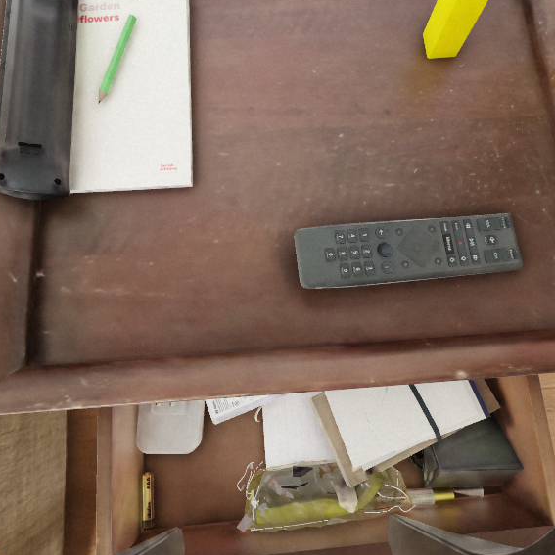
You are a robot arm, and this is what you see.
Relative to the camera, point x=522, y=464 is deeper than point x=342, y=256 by 2 in.
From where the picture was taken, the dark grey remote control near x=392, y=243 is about 12 in away.
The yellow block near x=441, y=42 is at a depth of 14 in.
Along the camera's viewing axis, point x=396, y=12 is 15 in out.
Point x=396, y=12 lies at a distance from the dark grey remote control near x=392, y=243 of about 9 in.
